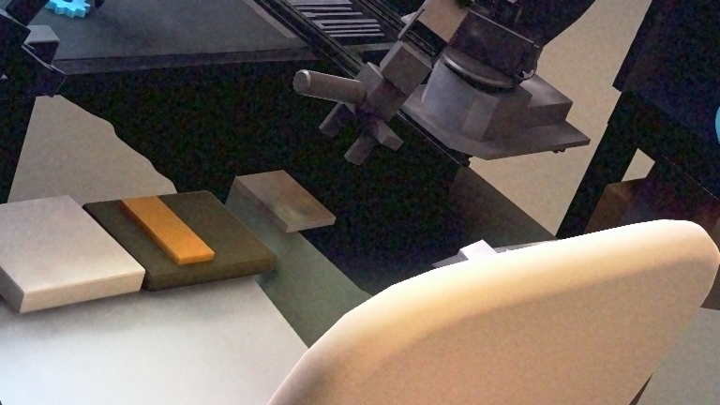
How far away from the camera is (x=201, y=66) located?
1.810 m

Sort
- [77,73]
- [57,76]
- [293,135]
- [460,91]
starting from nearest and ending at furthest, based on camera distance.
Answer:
[57,76], [77,73], [460,91], [293,135]

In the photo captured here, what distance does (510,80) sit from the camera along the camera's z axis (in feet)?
5.920

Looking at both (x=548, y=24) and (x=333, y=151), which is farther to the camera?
(x=333, y=151)

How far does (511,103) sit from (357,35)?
0.301 meters

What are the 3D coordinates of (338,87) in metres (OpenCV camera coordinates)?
(-0.020, -0.111, 1.532)

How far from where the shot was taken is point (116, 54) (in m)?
1.752

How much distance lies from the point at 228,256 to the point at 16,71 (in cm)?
57.9

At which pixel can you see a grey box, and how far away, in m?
[282,210], 2.022 m

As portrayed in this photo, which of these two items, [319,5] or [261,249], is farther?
[319,5]

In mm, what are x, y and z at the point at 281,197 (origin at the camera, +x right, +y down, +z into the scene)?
(-101, -7, 2050)

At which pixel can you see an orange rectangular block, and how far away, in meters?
(185, 253), 1.802 meters

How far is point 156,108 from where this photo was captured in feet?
8.459

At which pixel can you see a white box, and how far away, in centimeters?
[72, 258], 173.5 centimeters

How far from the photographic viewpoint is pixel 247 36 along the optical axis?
191.6cm

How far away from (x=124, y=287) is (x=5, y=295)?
0.138 m

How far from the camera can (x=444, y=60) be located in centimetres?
180.1

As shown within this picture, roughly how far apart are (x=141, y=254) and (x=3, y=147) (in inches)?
38.62

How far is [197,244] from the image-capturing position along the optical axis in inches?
72.03

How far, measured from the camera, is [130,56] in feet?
5.781
